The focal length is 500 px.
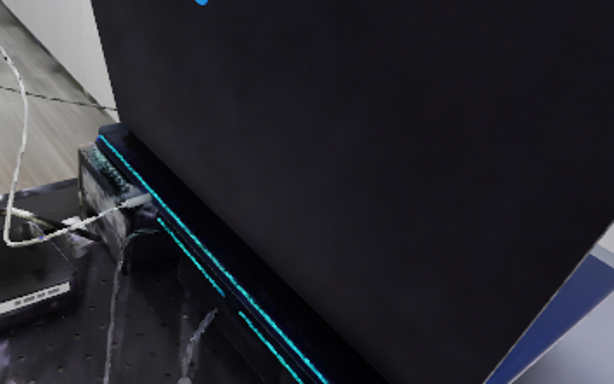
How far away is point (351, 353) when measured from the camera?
0.34 m

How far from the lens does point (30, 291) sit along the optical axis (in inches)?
15.68

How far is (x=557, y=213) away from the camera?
0.628 ft

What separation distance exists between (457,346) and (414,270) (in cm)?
4.4

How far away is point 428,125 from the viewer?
0.706ft

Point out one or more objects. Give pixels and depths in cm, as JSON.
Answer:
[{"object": "laptop", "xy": [428, 184], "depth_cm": 22.9}]

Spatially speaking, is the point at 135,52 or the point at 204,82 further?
the point at 135,52

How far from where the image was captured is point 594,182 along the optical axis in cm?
17.8

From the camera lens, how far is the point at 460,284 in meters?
0.24

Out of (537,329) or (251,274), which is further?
(537,329)

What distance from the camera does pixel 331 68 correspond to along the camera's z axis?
24.1 centimetres

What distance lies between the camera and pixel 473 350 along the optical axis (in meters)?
0.26

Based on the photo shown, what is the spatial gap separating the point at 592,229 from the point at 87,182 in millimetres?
453

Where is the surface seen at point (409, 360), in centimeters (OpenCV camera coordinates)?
(5.8, 9.9, 30.1)

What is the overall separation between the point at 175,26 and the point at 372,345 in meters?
0.24

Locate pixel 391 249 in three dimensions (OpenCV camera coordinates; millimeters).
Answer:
(41, 30, 267)

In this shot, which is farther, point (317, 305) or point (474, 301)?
point (317, 305)

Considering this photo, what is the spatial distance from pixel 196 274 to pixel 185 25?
243mm
